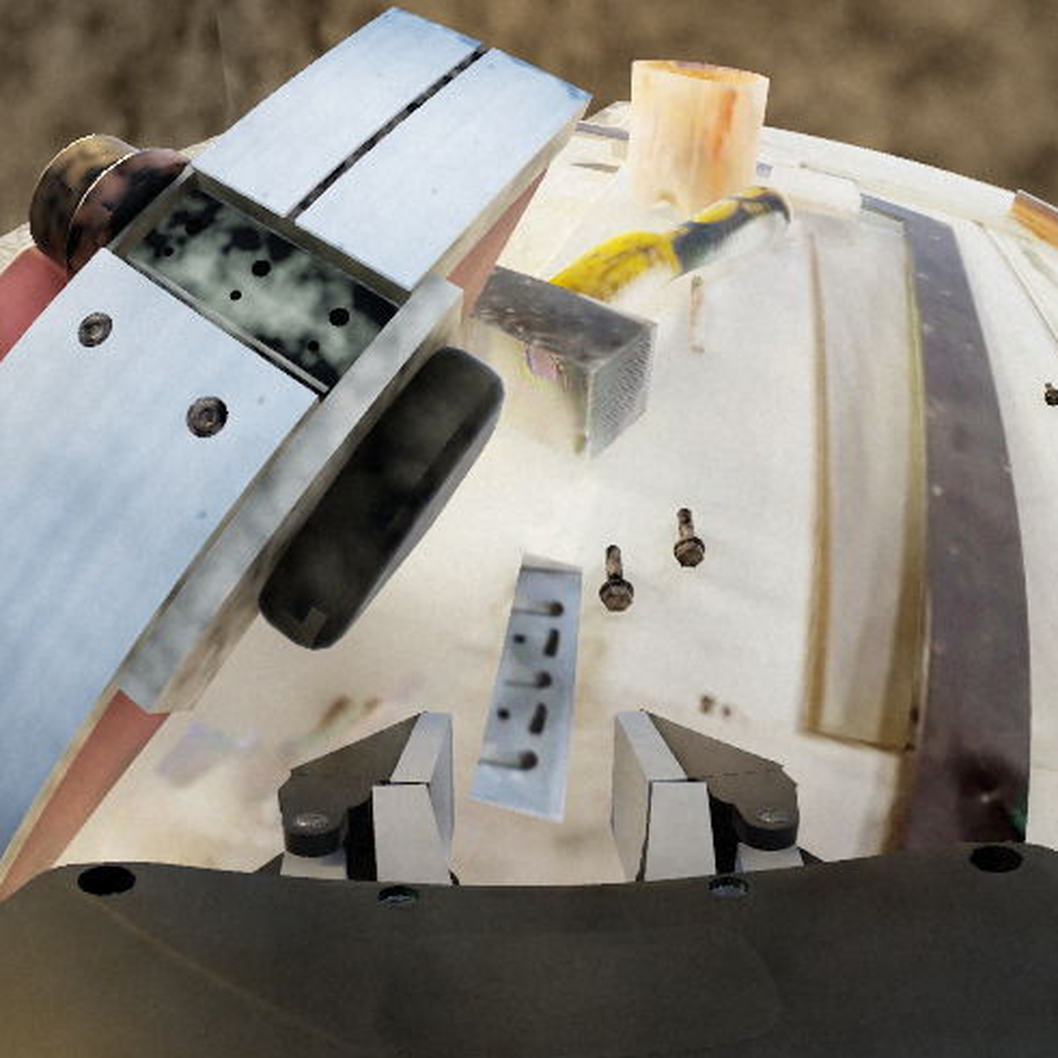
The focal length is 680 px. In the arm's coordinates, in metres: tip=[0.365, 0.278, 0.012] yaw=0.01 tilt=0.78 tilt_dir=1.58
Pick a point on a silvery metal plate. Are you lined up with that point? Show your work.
Silvery metal plate: pixel (533, 686)
Where the gripper would land if it went straight down: (529, 827)
Gap right in the picture ≈ 0.001 m
Gap up in the picture ≈ 0.040 m
Picture right, in the arm's axes = (cos(yaw), sin(yaw)) = (cos(0.01), sin(0.01)) = (1.000, 0.010)
Picture up, in the arm's axes = (-sin(yaw), cos(yaw)) = (-0.010, 1.000)
Move = gap right · picture right + gap up · picture up = 0.001 · (1.000, 0.010) + 0.040 · (-0.010, 1.000) = (0.001, 0.040) m
Target = tip + move = (0.365, 0.278) + (0.001, 0.040) = (0.366, 0.318) m
Distance to move = √(0.001² + 0.040²) = 0.040 m
Lined up (within 0.02 m)? 0.040 ≥ 0.02, so no
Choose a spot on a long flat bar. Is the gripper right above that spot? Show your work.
Long flat bar: pixel (975, 686)
Where the gripper would land if it went straight down: (529, 827)
Gap right in the picture ≈ 0.141 m
Gap up in the picture ≈ 0.029 m
Picture right, in the arm's axes = (cos(yaw), sin(yaw)) = (cos(0.01), sin(0.01)) = (1.000, 0.010)
Picture up, in the arm's axes = (-sin(yaw), cos(yaw)) = (-0.010, 1.000)
Move = gap right · picture right + gap up · picture up = 0.141 · (1.000, 0.010) + 0.029 · (-0.010, 1.000) = (0.141, 0.030) m
Target = tip + move = (0.365, 0.278) + (0.141, 0.030) = (0.506, 0.308) m
Distance to move = √(0.141² + 0.030²) = 0.144 m
Lined up (within 0.02 m)? 0.144 ≥ 0.02, so no
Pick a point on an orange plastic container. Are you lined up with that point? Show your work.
Orange plastic container: pixel (710, 121)
Where the gripper would land if it went straight down: (529, 827)
Gap right in the picture ≈ 0.120 m
Gap up in the picture ≈ 0.377 m
Picture right, in the arm's axes = (cos(yaw), sin(yaw)) = (cos(0.01), sin(0.01)) = (1.000, 0.010)
Picture up, in the arm's axes = (-sin(yaw), cos(yaw)) = (-0.010, 1.000)
Move = gap right · picture right + gap up · picture up = 0.120 · (1.000, 0.010) + 0.377 · (-0.010, 1.000) = (0.116, 0.378) m
Target = tip + move = (0.365, 0.278) + (0.116, 0.378) = (0.481, 0.656) m
Distance to move = √(0.116² + 0.378²) = 0.395 m
Lined up (within 0.02 m)? 0.395 ≥ 0.02, so no
